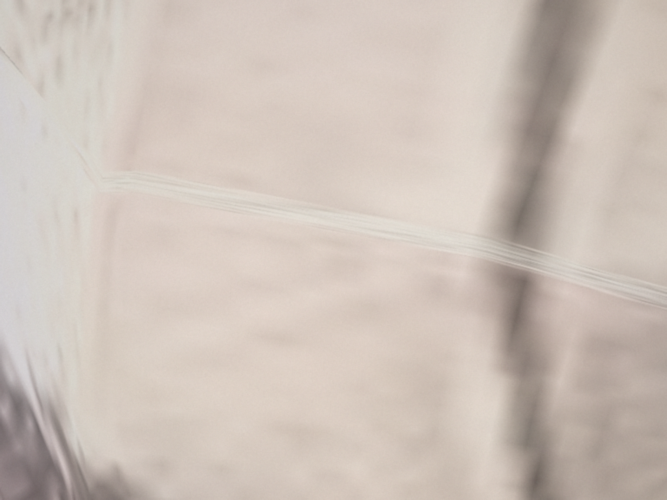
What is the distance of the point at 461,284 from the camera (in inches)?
1.43

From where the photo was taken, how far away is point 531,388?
0.041 metres

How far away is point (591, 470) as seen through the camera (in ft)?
0.146

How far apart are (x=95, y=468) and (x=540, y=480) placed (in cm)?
2.8

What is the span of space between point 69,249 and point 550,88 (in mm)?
23

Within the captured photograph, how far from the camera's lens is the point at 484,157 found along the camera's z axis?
1.26 inches

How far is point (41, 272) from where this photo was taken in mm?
33

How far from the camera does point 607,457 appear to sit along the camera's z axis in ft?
0.145

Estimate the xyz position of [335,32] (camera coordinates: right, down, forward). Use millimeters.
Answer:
(0, -9, 29)

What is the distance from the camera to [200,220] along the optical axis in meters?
0.034

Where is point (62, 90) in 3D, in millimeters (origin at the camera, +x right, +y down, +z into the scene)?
(-11, -7, 29)

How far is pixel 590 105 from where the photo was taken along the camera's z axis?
1.21 inches

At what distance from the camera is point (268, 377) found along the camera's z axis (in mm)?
38

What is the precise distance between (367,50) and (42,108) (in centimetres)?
1.4

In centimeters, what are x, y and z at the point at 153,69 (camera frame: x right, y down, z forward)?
(-0.8, -0.8, 3.0)

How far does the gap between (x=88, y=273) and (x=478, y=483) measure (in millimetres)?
28
